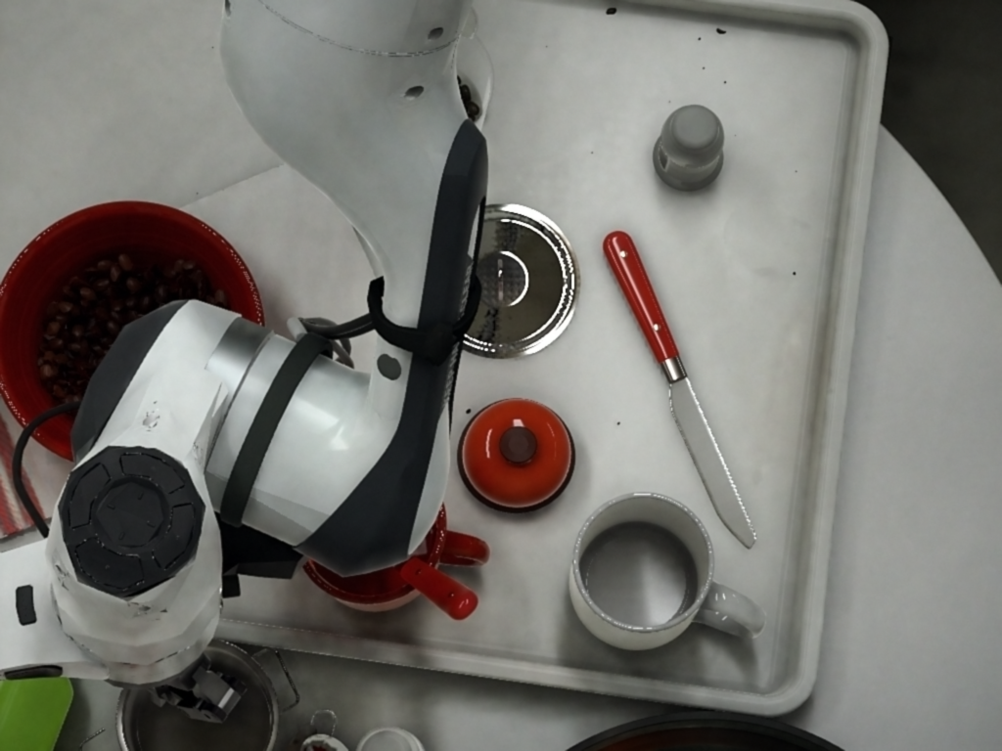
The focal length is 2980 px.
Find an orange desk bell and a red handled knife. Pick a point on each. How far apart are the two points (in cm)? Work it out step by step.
Orange desk bell: pixel (520, 443), depth ~ 176.9 cm
Red handled knife: pixel (716, 470), depth ~ 180.6 cm
Offset in the image plane ~ 12.1 cm
Depth offset = 180.6 - 176.9 = 3.7 cm
Straight-line distance = sqrt(offset in the image plane**2 + depth offset**2) = sqrt(12.1**2 + 3.7**2) = 12.7 cm
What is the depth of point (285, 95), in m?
1.356
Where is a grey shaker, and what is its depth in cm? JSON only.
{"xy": [690, 164], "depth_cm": 179.6}
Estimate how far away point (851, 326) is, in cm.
180.2
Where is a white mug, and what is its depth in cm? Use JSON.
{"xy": [636, 594], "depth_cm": 178.8}
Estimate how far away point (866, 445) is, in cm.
181.9
